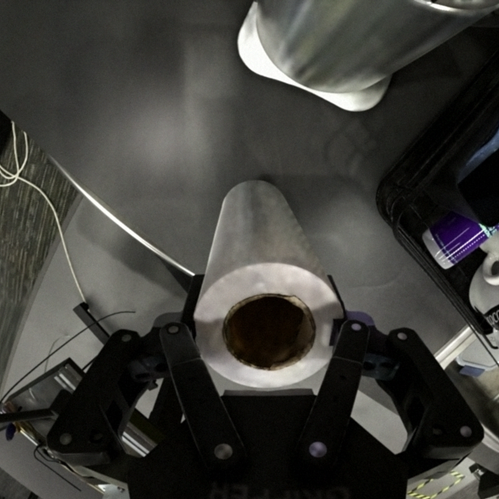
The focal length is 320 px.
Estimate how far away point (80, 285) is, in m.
1.403
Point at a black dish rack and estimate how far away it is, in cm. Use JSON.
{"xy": [410, 198], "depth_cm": 23.4}
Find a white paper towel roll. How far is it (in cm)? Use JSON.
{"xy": [252, 331], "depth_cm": 16.4}
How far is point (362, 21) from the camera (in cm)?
12.3
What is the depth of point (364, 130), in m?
0.328
